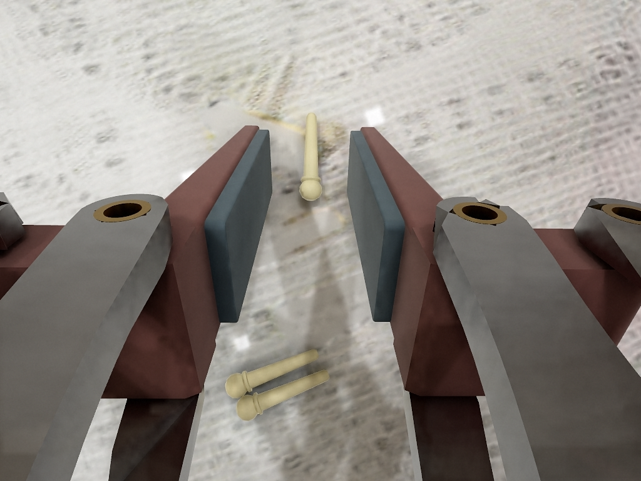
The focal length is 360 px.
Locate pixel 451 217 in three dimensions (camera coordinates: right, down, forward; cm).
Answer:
(1.5, -0.3, 4.1)

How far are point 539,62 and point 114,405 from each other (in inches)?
7.30

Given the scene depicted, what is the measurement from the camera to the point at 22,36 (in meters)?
0.125

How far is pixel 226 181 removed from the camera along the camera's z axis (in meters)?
0.065

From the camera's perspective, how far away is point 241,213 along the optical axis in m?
0.064

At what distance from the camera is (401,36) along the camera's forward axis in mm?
129

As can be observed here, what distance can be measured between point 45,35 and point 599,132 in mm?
197

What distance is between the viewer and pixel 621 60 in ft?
0.427

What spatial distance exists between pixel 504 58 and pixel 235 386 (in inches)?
5.66

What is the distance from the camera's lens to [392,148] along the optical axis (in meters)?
0.085

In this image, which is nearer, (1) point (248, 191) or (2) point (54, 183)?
(1) point (248, 191)

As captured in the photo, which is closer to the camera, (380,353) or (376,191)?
(376,191)

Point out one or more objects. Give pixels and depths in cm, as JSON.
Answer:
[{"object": "cream bridge pin", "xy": [306, 190], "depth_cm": 11.5}]

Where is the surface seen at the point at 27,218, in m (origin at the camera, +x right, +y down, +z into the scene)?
(-0.096, -0.007, 0.119)

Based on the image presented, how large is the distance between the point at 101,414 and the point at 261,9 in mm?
146

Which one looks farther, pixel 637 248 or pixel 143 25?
pixel 143 25

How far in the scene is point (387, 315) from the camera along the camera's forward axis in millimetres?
61

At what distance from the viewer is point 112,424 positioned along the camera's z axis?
0.373 ft
